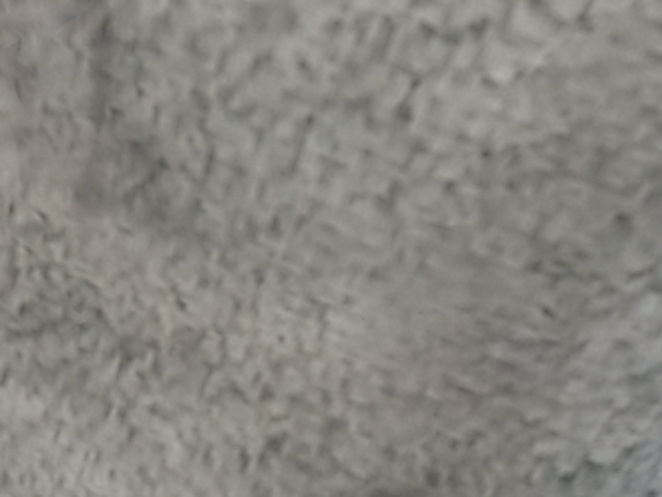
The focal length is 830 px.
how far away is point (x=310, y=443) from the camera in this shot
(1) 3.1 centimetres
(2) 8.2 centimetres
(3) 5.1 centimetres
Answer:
(2)
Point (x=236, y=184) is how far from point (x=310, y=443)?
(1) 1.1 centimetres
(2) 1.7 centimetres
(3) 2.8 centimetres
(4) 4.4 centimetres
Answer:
(3)
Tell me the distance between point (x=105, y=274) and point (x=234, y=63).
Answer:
2.7 centimetres
